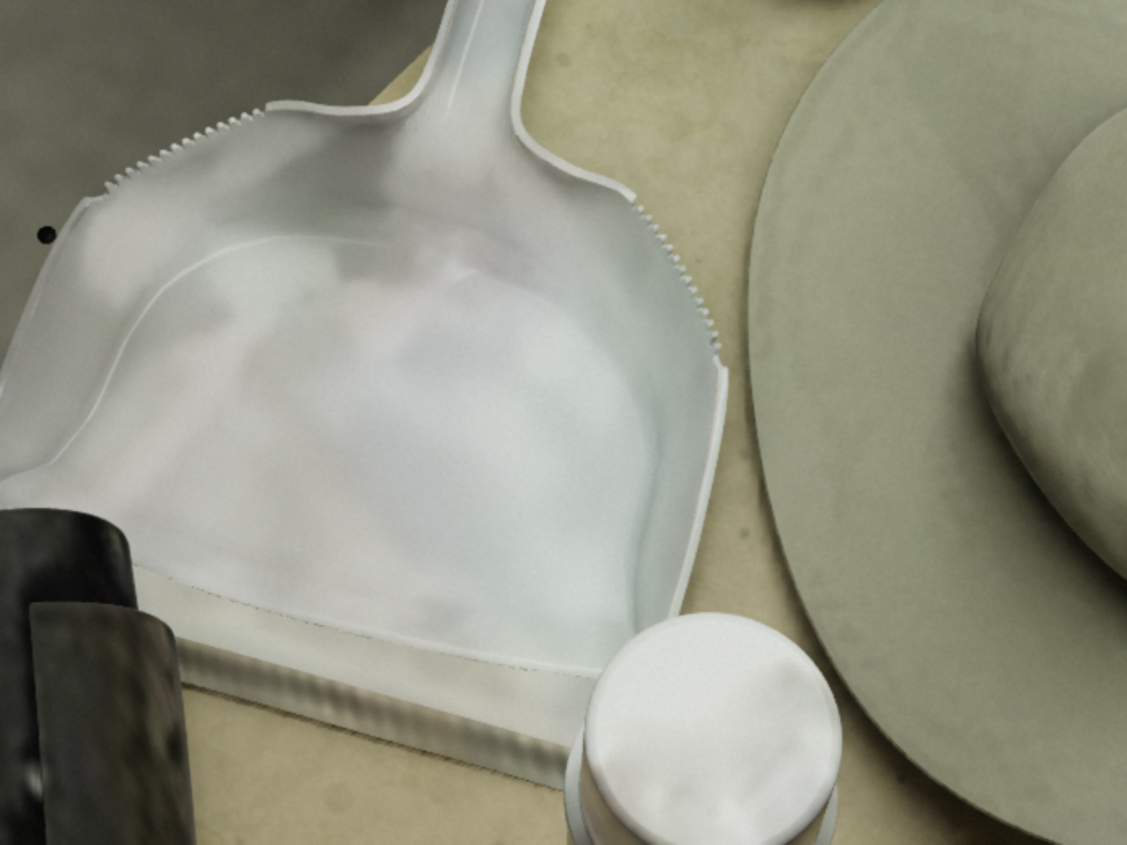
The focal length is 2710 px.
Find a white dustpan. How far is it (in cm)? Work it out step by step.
Location: (334, 300)
Edges: (125, 172), (719, 351)
Apparent span = √((719 - 125)² + (351 - 172)²) = 620 px
Physical span ≈ 21.8 cm
Distance from the camera = focal length · physical span / apparent span = 2710 · 21.8 / 620 = 95.3 cm
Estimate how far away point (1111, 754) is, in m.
0.836
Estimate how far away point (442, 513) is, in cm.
94.2
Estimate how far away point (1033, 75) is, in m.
0.961
